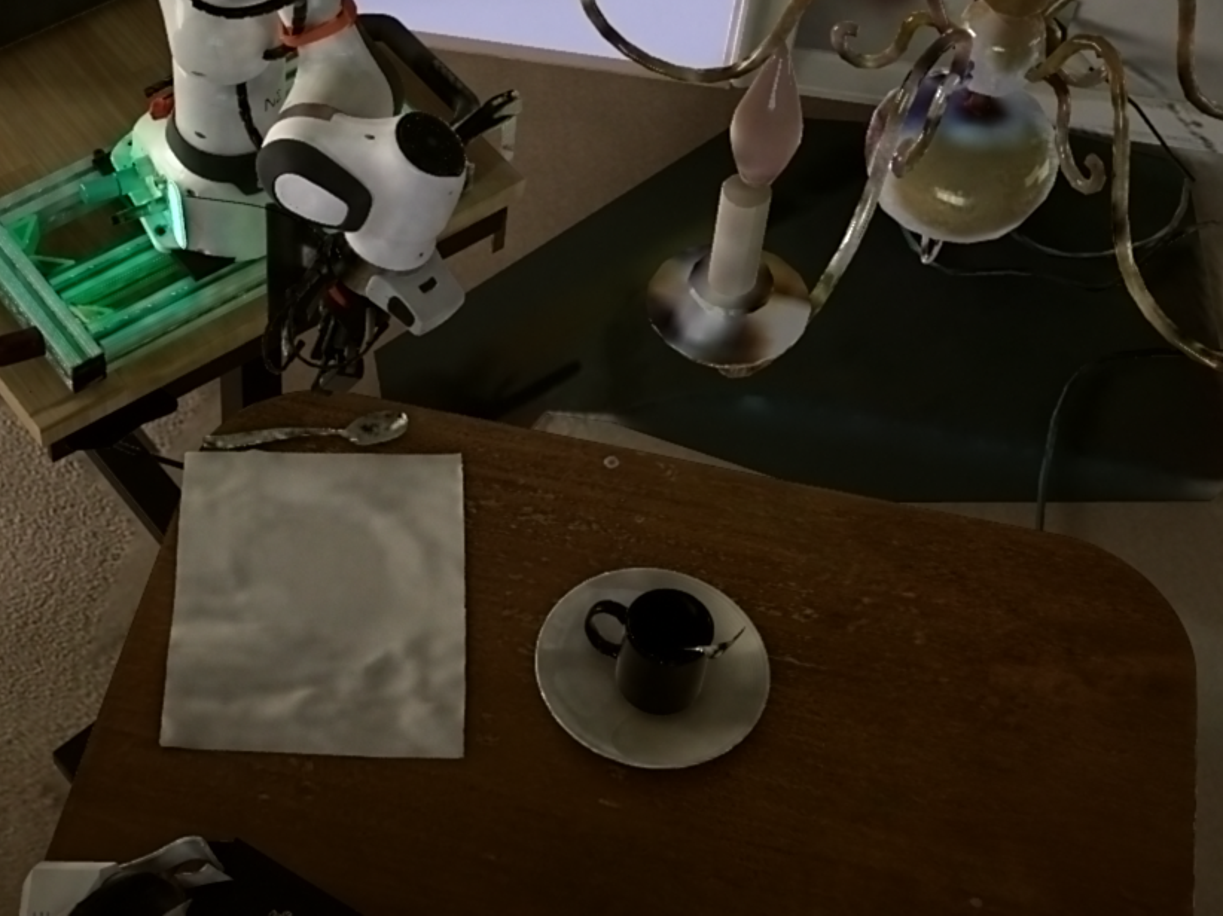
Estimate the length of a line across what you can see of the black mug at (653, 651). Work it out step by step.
Actual size ≈ 11.8 cm
Endpoints: (642, 594), (667, 715)
Apparent size = sqrt((667 - 642)^2 + (715 - 594)^2) = 124 px
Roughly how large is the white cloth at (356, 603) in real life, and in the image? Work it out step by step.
Actual size ≈ 27.8 cm
Endpoints: (174, 599), (464, 606)
Apparent size = sqrt((464 - 174)^2 + (606 - 599)^2) = 290 px
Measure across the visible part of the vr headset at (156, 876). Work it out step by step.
Actual size ≈ 16.8 cm
Endpoints: (28, 876), (228, 876)
Apparent size = 228 - 28 = 200 px
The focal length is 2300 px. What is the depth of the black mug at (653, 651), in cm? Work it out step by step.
Depth = focal length * actual size / apparent size = 2300 * 11.8 / 124 = 218.9 cm
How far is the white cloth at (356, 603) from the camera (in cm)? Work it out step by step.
Depth = focal length * actual size / apparent size = 2300 * 27.8 / 290 = 220.5 cm
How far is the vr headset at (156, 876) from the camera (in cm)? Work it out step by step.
Depth = focal length * actual size / apparent size = 2300 * 16.8 / 200 = 193.2 cm
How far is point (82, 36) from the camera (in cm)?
265.4
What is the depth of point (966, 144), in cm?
135.2
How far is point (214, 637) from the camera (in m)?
2.185
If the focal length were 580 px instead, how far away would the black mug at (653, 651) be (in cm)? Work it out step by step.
Depth = focal length * actual size / apparent size = 580 * 11.8 / 124 = 55.2 cm
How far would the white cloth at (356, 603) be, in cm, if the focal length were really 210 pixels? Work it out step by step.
Depth = focal length * actual size / apparent size = 210 * 27.8 / 290 = 20.1 cm
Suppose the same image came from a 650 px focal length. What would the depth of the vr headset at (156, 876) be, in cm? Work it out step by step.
Depth = focal length * actual size / apparent size = 650 * 16.8 / 200 = 54.6 cm
